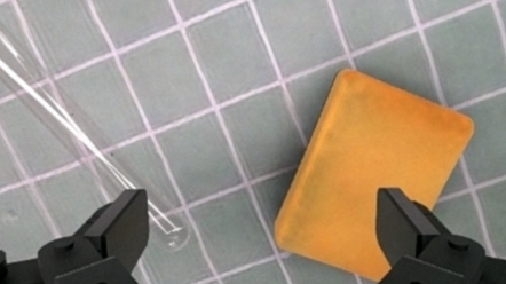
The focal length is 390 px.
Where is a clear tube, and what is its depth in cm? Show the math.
Position in the image: (6, 55)
Edges: (34, 116), (63, 88)
Size in pixels = √((63 − 34)² + (116 − 88)²) = 40 px
Real size ≈ 2.0 cm
Depth = focal length × real size ÷ size in pixels = 390 × 2.0 ÷ 40 = 19.5 cm
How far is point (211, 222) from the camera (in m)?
0.225
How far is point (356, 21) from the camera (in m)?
0.203
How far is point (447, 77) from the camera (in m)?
0.207
